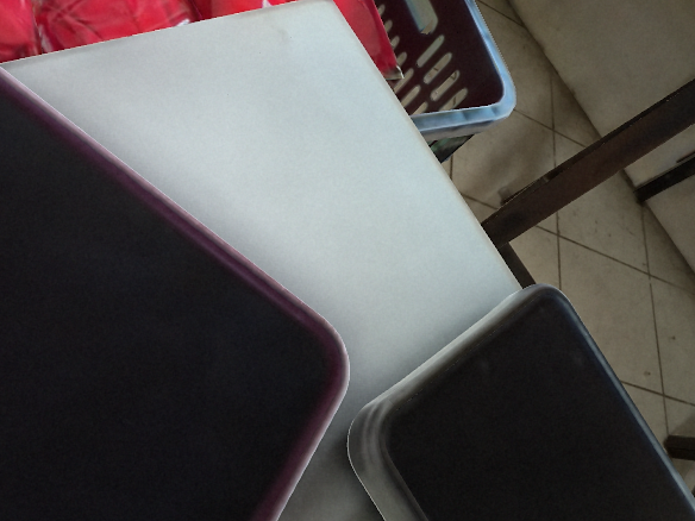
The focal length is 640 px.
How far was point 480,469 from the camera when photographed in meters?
0.145

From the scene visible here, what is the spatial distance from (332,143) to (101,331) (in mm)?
85

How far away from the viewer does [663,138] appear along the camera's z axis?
2.466 ft

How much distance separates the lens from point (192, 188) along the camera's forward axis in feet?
0.498

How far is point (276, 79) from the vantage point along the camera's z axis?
0.176 metres

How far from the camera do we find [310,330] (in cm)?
14.0

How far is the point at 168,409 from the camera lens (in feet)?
0.393

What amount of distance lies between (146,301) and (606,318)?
57.84 inches

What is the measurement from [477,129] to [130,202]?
0.460 meters

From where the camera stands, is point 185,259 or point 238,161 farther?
point 238,161

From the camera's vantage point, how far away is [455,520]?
137mm

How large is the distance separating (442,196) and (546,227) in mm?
1344

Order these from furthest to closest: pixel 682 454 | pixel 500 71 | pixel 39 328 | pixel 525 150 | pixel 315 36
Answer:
pixel 525 150 → pixel 682 454 → pixel 500 71 → pixel 315 36 → pixel 39 328

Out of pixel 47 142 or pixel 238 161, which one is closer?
pixel 47 142

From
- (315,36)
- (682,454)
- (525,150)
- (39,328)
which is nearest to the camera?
(39,328)

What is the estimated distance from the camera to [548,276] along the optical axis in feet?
4.600

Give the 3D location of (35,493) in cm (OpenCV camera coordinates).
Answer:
(-5.1, 3.8, 10.5)

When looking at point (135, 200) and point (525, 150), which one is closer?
point (135, 200)

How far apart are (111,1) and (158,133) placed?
0.460 metres

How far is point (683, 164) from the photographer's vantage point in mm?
1521

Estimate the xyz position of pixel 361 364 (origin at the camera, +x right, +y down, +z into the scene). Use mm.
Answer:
(3, 25, 156)

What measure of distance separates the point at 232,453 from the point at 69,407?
0.030 metres

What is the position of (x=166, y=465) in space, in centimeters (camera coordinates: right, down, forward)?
(-3.3, 3.7, 11.6)
